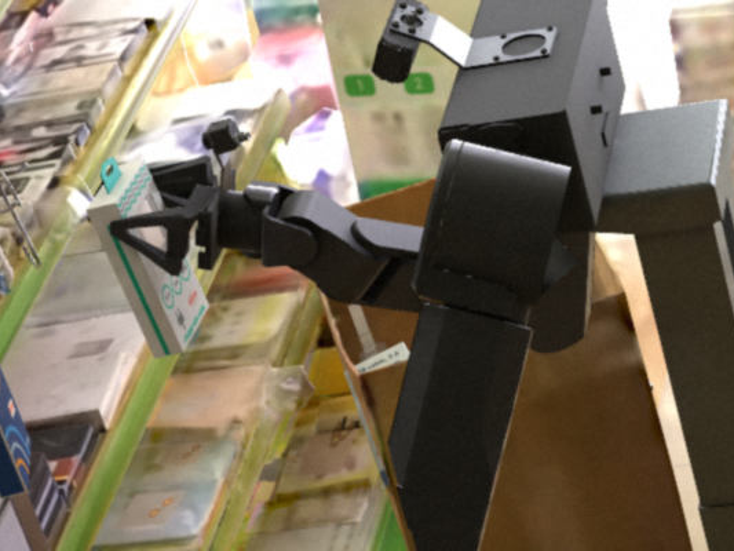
farther item, the point at x=507, y=32 vs the point at x=624, y=429: point at x=624, y=429
depth order the green edged shelf at x=99, y=491 vs the point at x=526, y=6 - farther: green edged shelf at x=99, y=491
line length the green edged shelf at x=99, y=491 to the point at x=705, y=108 (m): 1.1
